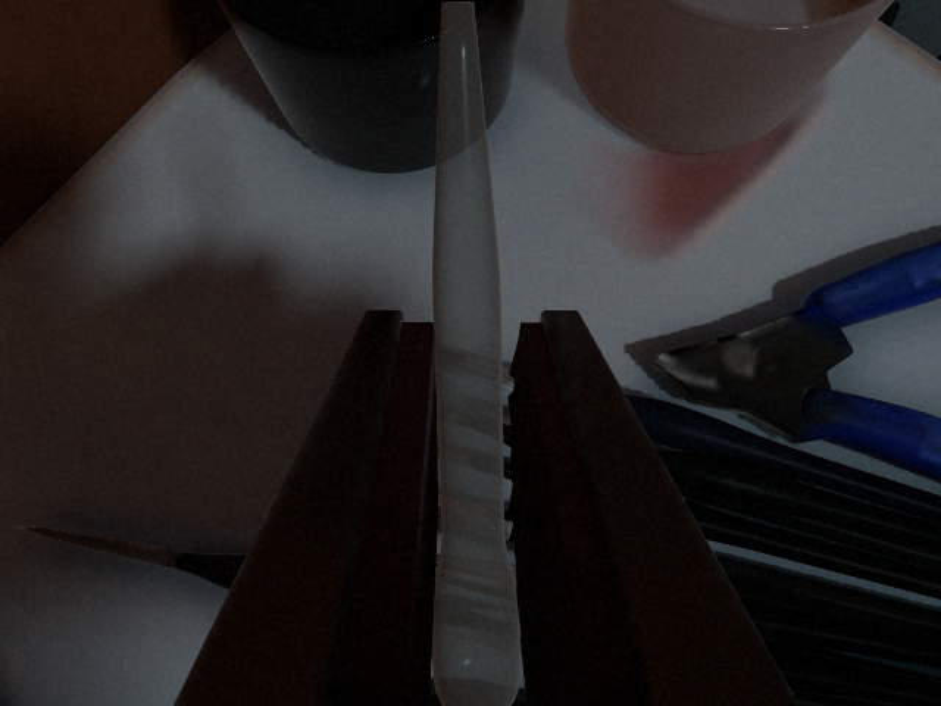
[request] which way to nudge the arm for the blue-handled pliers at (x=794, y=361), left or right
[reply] Right
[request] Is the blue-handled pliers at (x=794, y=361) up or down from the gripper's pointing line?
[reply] Down
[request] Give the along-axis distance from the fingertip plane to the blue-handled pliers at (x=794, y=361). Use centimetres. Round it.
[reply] 9 centimeters
